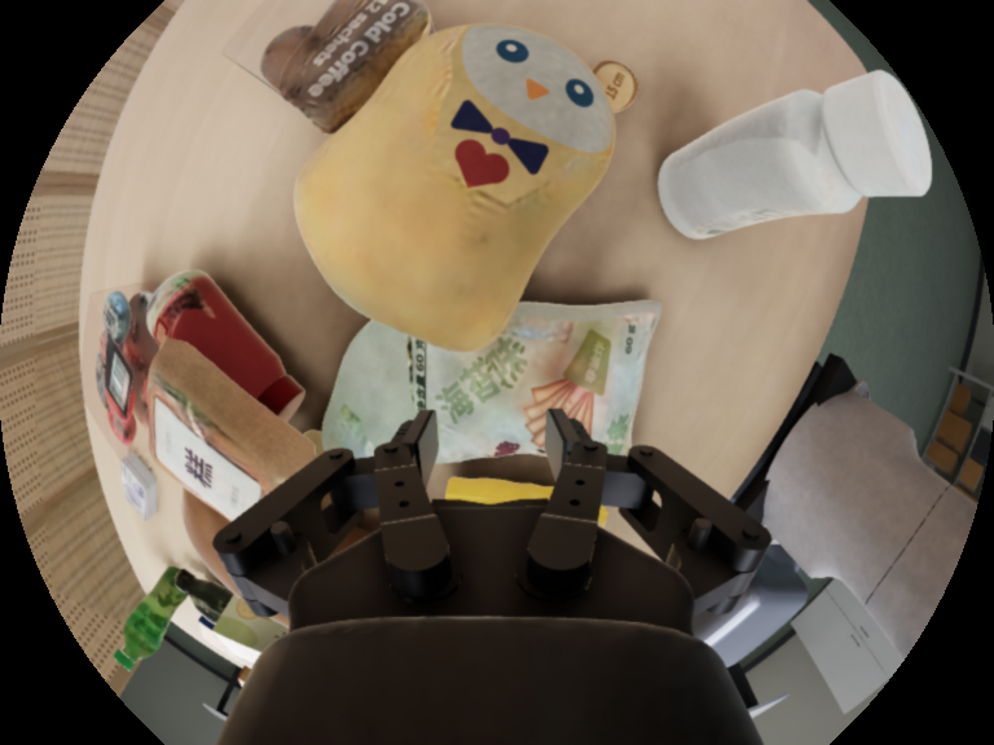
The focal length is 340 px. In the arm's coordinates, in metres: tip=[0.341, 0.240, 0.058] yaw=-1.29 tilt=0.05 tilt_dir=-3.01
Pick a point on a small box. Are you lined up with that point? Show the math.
Small box: pixel (135, 481)
Where the gripper would land: (491, 411)
Error right in the picture: about -0.396 m
Error up in the picture: about -0.104 m
Picture right, in the arm's axes = (cos(yaw), sin(yaw)) = (cos(-1.29), sin(-1.29)) = (0.277, -0.961)
Picture up, in the arm's axes = (-sin(yaw), cos(yaw)) = (0.961, 0.277)
Move = error right * picture right + error up * picture up = -0.396 * (0.277, -0.961) + (-0.104) * (0.961, 0.277) = (-0.210, 0.352) m
New position = tip + move = (0.341, 0.240) + (-0.210, 0.352) = (0.131, 0.592) m
Length of the move = sqrt((-0.210)^2 + 0.352^2) = 0.410 m
Lined up (within 0.02 m)? 0.410 >= 0.02, so no
